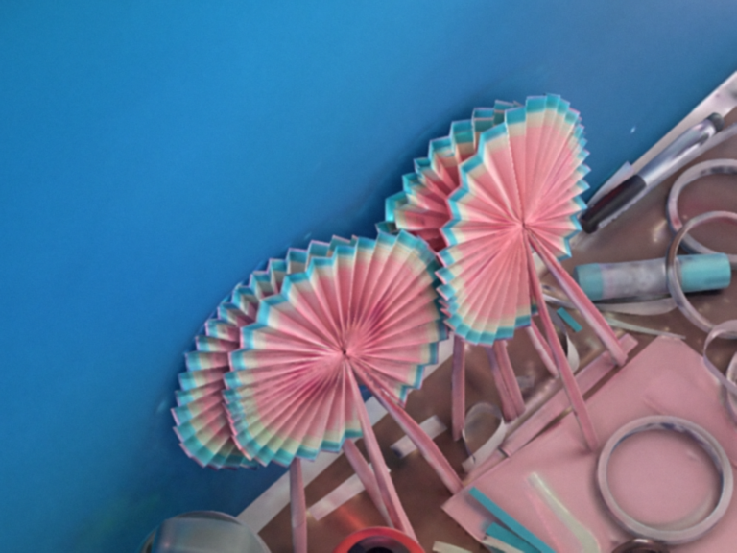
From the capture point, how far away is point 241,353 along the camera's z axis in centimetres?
84.5

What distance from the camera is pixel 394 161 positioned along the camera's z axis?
34.36 inches

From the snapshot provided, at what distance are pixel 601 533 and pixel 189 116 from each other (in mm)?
493

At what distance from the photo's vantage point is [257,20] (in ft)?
2.207

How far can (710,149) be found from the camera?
3.971ft

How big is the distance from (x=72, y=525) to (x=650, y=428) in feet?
1.356

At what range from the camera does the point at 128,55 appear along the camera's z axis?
619 millimetres

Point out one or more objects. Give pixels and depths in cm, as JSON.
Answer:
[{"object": "tape ring", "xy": [671, 204], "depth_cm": 117.3}, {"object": "pale tape roll", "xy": [630, 429], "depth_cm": 107.9}, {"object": "glue stick", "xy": [652, 273], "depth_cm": 112.6}, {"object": "paper fan", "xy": [387, 303], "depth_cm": 88.8}, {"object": "marker", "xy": [683, 141], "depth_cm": 119.3}, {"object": "thin ring", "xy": [678, 295], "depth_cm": 111.5}]

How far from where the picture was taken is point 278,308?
2.765ft

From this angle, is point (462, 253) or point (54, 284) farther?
point (462, 253)

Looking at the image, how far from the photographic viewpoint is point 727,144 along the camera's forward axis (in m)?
1.213

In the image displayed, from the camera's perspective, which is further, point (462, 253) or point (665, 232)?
point (665, 232)

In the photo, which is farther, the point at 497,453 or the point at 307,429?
the point at 497,453

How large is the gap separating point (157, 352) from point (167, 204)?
11.6cm

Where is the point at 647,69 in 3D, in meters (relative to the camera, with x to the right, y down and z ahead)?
(0.188, -0.139, 1.086)

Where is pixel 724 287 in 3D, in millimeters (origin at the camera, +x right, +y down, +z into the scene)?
(251, 8, 1138)

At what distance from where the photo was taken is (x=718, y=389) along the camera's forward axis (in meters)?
1.106

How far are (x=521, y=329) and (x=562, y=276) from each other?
0.137m
